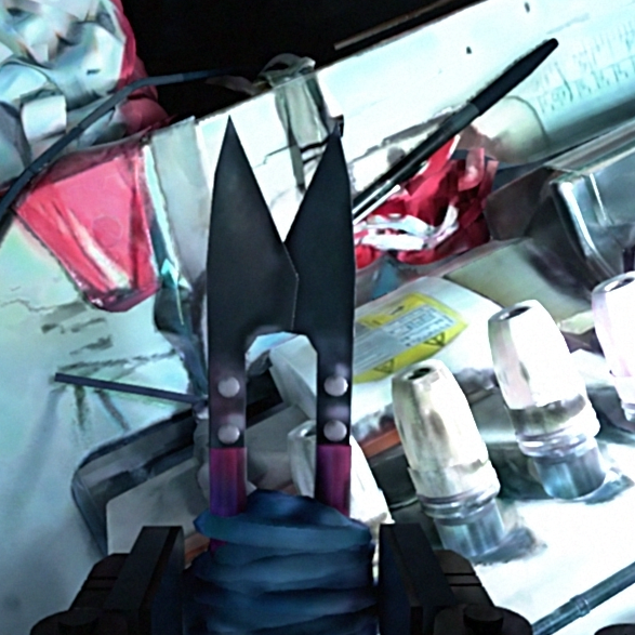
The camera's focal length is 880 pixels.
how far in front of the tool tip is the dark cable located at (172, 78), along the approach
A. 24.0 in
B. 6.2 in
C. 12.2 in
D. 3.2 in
C
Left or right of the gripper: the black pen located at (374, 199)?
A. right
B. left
A
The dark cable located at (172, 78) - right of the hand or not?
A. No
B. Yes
A
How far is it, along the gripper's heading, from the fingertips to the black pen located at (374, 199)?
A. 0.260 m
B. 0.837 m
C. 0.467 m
A
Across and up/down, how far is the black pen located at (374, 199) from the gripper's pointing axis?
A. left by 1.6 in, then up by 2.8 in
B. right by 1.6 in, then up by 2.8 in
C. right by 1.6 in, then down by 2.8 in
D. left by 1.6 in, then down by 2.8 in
B
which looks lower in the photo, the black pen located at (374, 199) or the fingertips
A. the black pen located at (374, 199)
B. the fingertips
B
